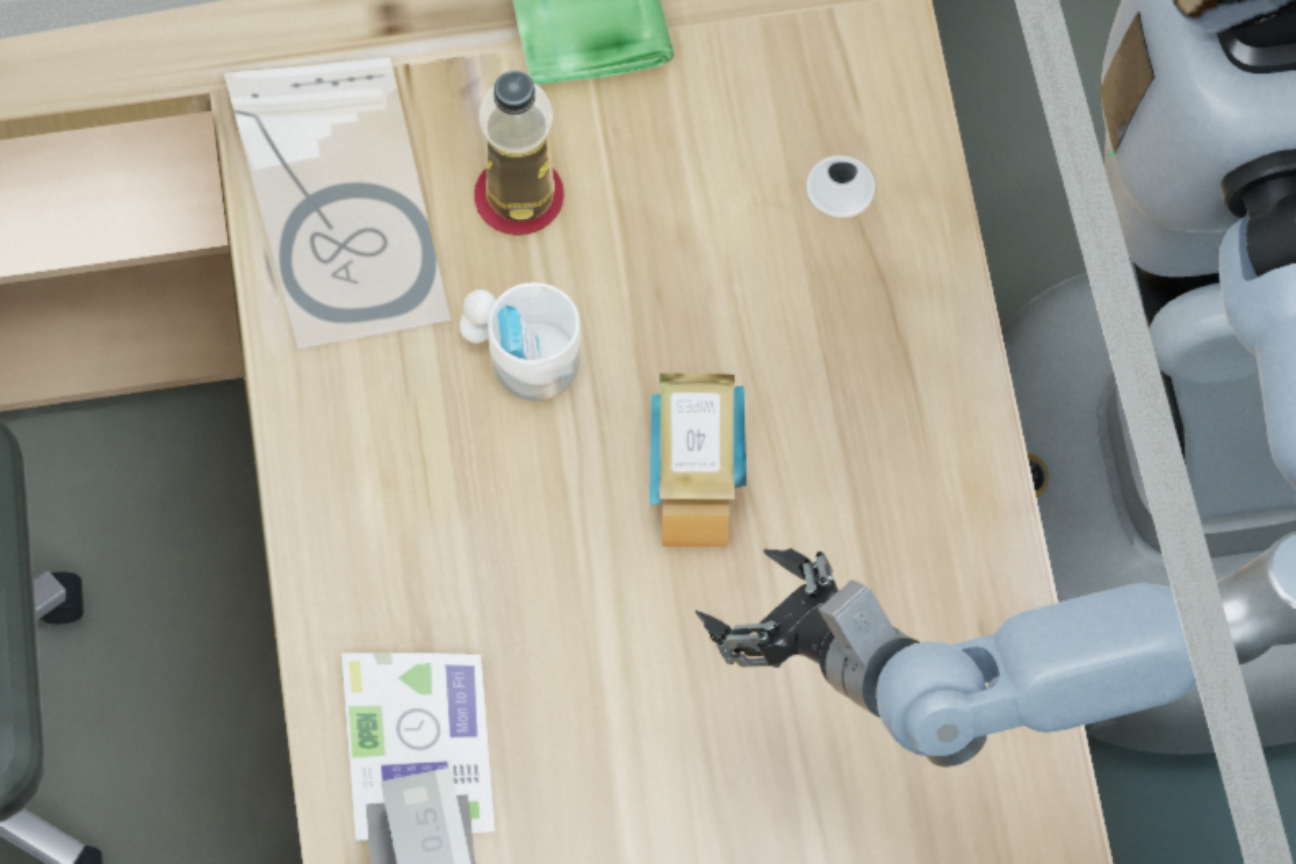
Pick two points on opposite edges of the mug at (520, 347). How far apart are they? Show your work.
Physical size: about 11.9 cm
Opposite edges: (520, 284), (520, 398)
Apparent size = 398 - 284 = 114 px
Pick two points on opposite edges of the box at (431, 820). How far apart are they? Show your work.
Physical size: about 6.7 cm
Opposite edges: (389, 829), (461, 815)
Apparent size = sqrt((461 - 389)^2 + (829 - 815)^2) = 73 px
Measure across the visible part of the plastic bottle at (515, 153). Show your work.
Physical size: about 6.5 cm
Opposite edges: (486, 154), (551, 152)
Apparent size = sqrt((551 - 486)^2 + (154 - 152)^2) = 65 px
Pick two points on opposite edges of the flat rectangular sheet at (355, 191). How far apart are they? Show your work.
Physical size: about 16.4 cm
Opposite edges: (261, 213), (416, 178)
Apparent size = sqrt((416 - 261)^2 + (213 - 178)^2) = 159 px
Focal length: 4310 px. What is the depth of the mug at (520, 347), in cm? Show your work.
Depth = focal length * physical size / apparent size = 4310 * 11.9 / 114 = 449.9 cm
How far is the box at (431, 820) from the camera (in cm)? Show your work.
Depth = focal length * physical size / apparent size = 4310 * 6.7 / 73 = 395.6 cm
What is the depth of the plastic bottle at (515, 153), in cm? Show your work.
Depth = focal length * physical size / apparent size = 4310 * 6.5 / 65 = 431.0 cm
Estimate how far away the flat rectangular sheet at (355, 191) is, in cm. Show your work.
Depth = focal length * physical size / apparent size = 4310 * 16.4 / 159 = 444.6 cm
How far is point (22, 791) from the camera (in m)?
4.544
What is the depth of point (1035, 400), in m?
4.878
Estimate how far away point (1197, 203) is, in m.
3.976
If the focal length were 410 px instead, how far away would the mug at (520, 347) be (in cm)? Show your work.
Depth = focal length * physical size / apparent size = 410 * 11.9 / 114 = 42.8 cm
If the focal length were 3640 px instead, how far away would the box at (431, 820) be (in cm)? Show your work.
Depth = focal length * physical size / apparent size = 3640 * 6.7 / 73 = 334.1 cm
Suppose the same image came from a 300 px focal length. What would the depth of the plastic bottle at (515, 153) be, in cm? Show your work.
Depth = focal length * physical size / apparent size = 300 * 6.5 / 65 = 30.0 cm
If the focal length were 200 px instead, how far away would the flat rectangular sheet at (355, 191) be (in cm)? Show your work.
Depth = focal length * physical size / apparent size = 200 * 16.4 / 159 = 20.6 cm
